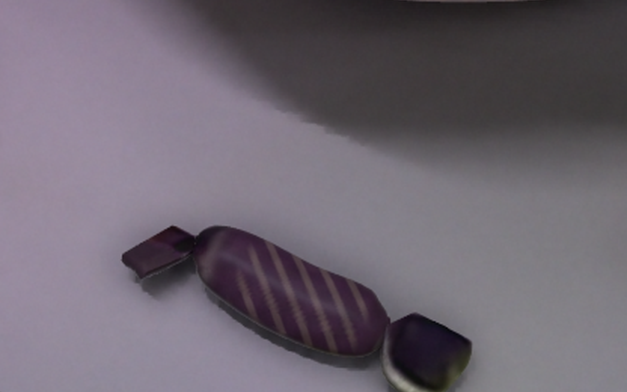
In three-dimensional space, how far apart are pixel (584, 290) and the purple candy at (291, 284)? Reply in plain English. ~74 mm
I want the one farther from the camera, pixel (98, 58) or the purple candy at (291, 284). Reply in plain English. Pixel (98, 58) lies farther out.
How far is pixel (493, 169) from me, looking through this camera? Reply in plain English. About 243 mm.
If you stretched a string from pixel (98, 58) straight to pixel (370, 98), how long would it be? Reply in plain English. My estimate is 75 mm.
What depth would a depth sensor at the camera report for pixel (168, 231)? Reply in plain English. The camera is 229 mm from pixel (168, 231).
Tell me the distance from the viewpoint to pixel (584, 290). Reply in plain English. Roughly 232 mm.
